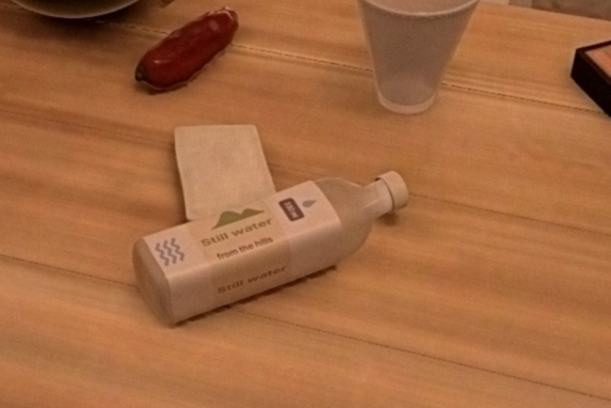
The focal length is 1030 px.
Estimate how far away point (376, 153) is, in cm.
86.7
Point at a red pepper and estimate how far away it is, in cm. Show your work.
Position in the image: (167, 60)
Opposite edges: (174, 30), (201, 68)
Apparent span = sqrt((201 - 174)**2 + (68 - 30)**2) = 47 px
True span ~ 4.3 cm
Depth = focal length * true span / apparent span = 1030 * 4.3 / 47 = 94.2 cm
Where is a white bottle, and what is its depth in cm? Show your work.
Position in the image: (318, 241)
Opposite edges: (138, 286), (392, 200)
Apparent span = sqrt((392 - 138)**2 + (286 - 200)**2) = 268 px
True span ~ 20.1 cm
Depth = focal length * true span / apparent span = 1030 * 20.1 / 268 = 77.2 cm
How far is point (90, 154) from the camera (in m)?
0.878
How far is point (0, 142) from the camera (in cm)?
89.3
